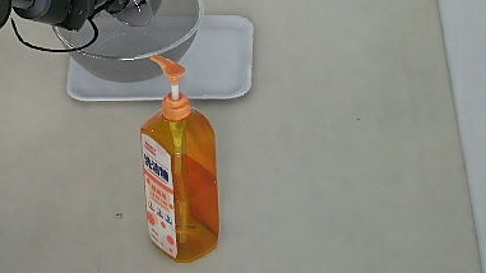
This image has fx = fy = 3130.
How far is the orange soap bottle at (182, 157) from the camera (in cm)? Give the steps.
True size ~ 9.9 cm
Edges: (143, 160), (216, 155)
Apparent size = sqrt((216 - 143)**2 + (160 - 155)**2) = 73 px
Depth = focal length * true size / apparent size = 3130 * 9.9 / 73 = 424.5 cm
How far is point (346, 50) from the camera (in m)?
4.475
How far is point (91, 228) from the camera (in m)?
4.196
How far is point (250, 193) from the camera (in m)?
4.232
